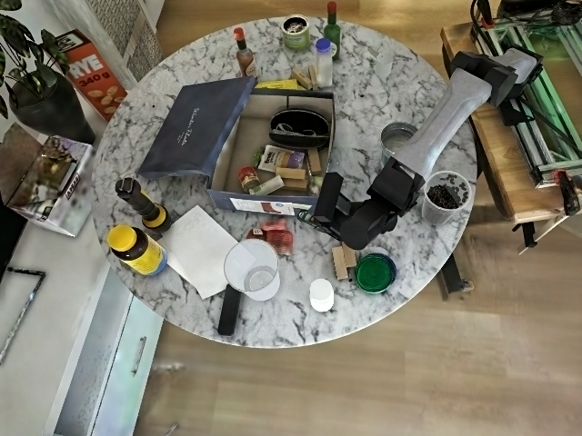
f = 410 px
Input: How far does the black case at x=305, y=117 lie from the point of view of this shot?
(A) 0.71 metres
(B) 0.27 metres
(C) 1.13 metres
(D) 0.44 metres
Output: C
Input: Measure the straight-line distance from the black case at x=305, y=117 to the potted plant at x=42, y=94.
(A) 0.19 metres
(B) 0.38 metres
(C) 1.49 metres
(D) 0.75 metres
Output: D
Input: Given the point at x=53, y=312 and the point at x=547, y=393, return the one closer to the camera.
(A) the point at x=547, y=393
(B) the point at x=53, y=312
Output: B
